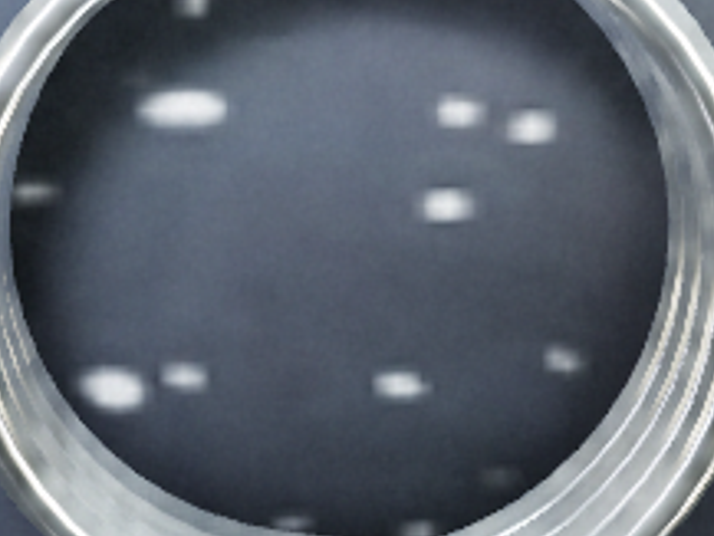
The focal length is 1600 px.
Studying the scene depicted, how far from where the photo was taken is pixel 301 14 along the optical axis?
122mm

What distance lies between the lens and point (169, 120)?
0.405 feet

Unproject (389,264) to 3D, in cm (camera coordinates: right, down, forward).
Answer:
(0.3, 0.0, 12.8)

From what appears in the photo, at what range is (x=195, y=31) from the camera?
12.2cm

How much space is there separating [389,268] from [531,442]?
0.019 m

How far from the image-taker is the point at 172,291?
127 millimetres

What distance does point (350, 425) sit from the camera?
0.433 ft

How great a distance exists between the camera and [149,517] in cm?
12.4

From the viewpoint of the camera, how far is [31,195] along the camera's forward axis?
0.124 metres

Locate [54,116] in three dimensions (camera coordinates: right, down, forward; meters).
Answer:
(-0.024, -0.012, 0.123)

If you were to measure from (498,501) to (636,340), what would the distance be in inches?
0.70

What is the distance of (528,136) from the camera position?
0.415 feet
